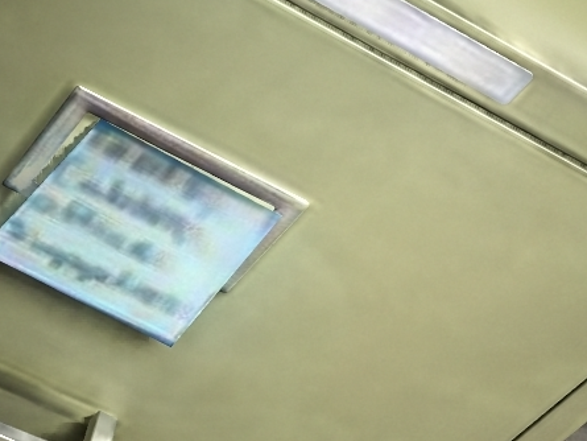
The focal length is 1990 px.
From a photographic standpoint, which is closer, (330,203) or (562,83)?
(562,83)

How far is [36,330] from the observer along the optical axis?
2.366 ft

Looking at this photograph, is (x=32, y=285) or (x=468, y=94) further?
(x=32, y=285)

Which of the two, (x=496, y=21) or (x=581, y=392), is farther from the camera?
(x=581, y=392)

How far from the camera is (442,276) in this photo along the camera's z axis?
68.6 cm

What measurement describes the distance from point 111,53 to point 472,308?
0.534 ft

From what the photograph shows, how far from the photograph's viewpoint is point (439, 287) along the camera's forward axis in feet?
2.264

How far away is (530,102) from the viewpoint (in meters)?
0.629

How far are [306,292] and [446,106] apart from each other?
10.0 cm

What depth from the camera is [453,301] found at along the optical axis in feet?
2.279

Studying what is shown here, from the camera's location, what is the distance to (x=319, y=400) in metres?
0.738

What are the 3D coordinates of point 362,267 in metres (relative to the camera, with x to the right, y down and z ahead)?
(0.024, 0.016, 0.686)

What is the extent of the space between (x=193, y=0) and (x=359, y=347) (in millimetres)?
165

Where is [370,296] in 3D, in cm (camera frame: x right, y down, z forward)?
(2.7, 2.7, 69.6)

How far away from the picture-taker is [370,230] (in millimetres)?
673

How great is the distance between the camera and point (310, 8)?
608 mm

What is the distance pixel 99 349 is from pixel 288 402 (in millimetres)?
73
